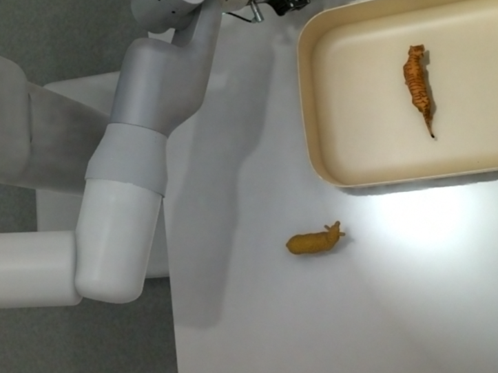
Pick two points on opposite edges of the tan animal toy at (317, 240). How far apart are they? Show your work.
Real size: about 8.1 cm
Edge pixels: (289, 250), (342, 232)
Size in the image = sqrt((342 - 289)^2 + (250 - 232)^2) = 56 px
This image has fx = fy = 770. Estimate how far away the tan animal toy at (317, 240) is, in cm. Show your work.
Depth = focal length * real size / size in the image = 770 * 8.1 / 56 = 111.4 cm
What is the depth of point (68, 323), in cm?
205.4
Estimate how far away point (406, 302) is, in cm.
105.2
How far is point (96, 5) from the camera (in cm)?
210.4
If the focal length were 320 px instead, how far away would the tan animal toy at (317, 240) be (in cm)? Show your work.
Depth = focal length * real size / size in the image = 320 * 8.1 / 56 = 46.3 cm
